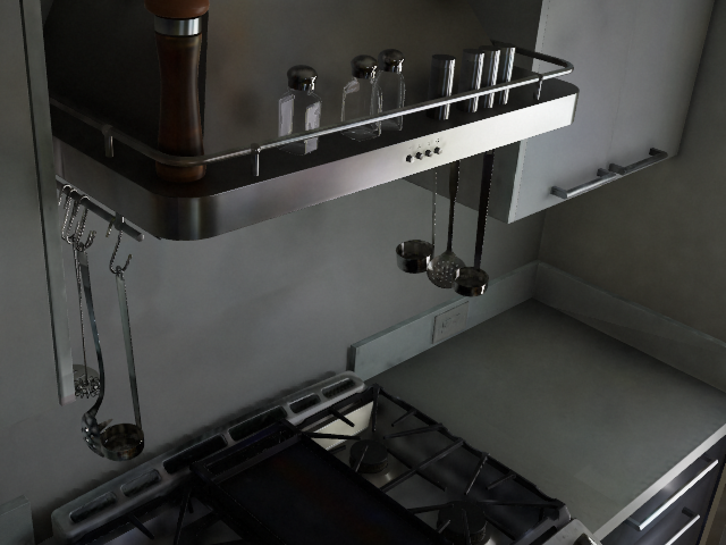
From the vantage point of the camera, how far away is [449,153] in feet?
4.050

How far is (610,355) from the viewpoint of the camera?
227.5 centimetres

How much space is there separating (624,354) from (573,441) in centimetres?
40.8

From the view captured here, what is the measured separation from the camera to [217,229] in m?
0.993

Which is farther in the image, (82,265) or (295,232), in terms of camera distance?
(295,232)

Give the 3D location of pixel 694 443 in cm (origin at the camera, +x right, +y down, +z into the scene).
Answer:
(71.3, 36.7, 198.6)

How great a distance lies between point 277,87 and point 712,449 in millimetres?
1507

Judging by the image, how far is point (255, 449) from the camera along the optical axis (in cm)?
180.4

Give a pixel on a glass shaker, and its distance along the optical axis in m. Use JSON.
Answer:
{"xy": [307, 112], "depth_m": 1.062}

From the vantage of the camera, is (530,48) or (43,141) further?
(530,48)

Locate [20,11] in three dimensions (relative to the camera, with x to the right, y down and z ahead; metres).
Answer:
(-0.339, -0.258, 0.916)

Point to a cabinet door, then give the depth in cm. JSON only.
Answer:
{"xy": [660, 126], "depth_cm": 199.3}

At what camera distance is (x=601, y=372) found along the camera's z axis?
2204mm

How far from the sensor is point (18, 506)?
153.6 cm

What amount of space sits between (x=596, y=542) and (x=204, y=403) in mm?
774

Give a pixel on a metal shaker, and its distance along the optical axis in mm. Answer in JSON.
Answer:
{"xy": [446, 70], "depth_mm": 1209}

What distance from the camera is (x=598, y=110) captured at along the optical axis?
1.777m

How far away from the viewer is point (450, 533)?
5.544 feet

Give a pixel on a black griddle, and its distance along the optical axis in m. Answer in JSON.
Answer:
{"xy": [270, 499], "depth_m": 1.646}

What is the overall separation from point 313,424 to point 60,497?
52.6 cm

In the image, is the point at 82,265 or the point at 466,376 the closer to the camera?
the point at 82,265

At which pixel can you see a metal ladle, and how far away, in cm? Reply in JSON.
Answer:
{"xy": [464, 279], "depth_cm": 171.5}
